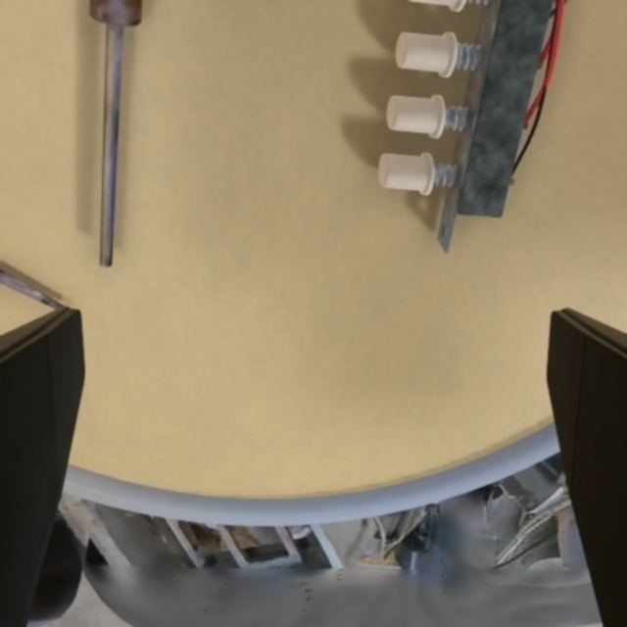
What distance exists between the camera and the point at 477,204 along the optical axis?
221mm

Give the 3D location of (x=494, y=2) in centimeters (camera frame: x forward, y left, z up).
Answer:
(19.6, -5.0, 8.7)

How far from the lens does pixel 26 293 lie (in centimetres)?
23.9

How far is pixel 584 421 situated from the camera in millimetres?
95

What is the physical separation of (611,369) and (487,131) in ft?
0.456

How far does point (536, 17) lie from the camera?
0.196 meters

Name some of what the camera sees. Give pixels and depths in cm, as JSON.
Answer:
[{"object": "brown screwdriver", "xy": [125, 17], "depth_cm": 19.1}, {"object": "grey push button switch block", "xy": [487, 127], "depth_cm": 21.0}]

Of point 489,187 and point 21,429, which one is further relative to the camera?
point 489,187

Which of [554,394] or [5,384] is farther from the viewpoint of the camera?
[554,394]

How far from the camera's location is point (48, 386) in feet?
0.313

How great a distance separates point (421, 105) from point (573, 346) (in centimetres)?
12.8

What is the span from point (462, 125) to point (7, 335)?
0.524ft

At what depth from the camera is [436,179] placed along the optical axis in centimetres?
22.3

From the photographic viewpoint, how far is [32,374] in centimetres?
9.1

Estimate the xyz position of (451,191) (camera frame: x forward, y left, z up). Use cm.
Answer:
(22.7, -4.5, 3.9)

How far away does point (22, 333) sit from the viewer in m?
0.093

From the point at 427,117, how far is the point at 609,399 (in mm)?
137

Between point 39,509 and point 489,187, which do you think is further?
point 489,187
